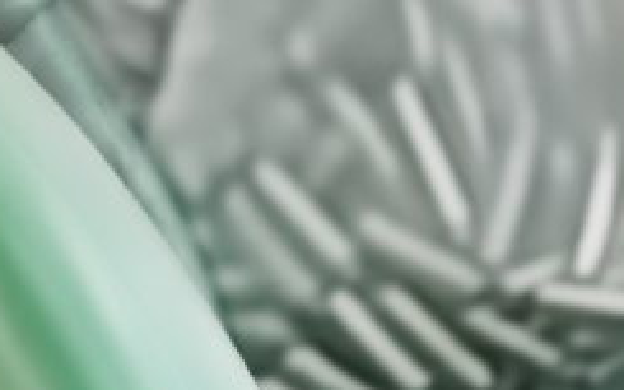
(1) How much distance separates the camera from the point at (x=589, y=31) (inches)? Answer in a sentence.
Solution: It's roughly 13.4 inches from the lens.
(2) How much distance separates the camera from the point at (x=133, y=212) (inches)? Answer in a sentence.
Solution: It's roughly 11.5 inches from the lens.
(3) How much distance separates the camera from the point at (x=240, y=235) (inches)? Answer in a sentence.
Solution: It's roughly 13.1 inches from the lens.
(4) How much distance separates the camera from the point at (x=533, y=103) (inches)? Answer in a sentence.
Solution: It's roughly 13.2 inches from the lens.
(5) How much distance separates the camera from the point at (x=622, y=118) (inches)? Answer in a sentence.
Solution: It's roughly 13.4 inches from the lens.
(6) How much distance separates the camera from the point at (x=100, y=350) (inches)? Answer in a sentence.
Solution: It's roughly 11.2 inches from the lens.
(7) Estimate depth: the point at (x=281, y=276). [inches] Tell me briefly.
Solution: Close to 13.1 inches.
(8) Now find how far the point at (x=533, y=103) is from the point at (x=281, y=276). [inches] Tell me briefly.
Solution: Roughly 1.6 inches.
